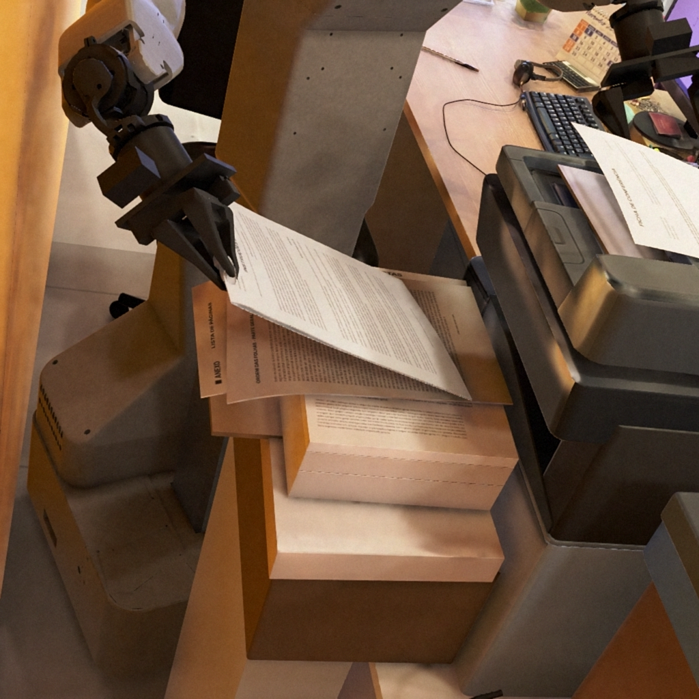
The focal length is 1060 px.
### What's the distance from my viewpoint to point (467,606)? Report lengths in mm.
1134 millimetres

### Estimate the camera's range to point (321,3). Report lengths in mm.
1189 millimetres

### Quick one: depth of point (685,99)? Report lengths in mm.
2076 millimetres

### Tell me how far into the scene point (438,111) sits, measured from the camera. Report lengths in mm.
2167 millimetres

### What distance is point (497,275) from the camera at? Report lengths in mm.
1073 millimetres

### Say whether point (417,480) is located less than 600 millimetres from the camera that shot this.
No

